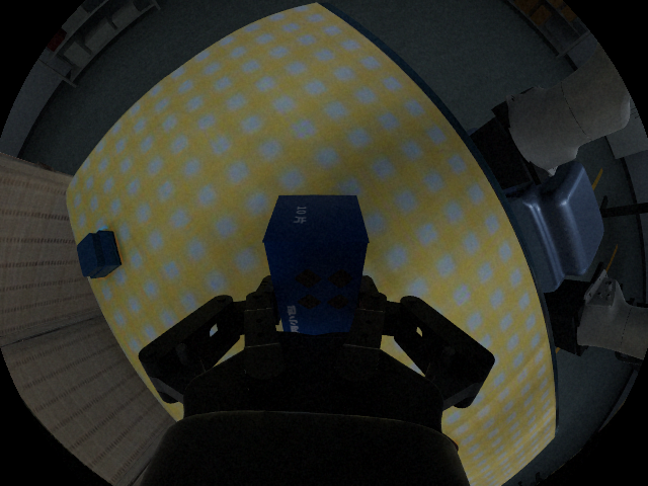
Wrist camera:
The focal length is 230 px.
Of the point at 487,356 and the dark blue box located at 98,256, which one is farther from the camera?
The dark blue box located at 98,256.

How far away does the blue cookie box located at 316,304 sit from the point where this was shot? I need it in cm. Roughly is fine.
12 centimeters.

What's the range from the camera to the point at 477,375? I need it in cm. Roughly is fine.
6 centimeters.

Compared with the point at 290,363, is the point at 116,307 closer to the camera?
No.

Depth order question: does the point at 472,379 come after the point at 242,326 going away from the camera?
No.

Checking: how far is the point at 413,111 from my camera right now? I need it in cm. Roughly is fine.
31 centimeters.

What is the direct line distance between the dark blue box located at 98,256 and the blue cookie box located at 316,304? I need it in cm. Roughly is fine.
37 centimeters.

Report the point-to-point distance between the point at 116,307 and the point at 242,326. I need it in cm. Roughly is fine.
39 centimeters.

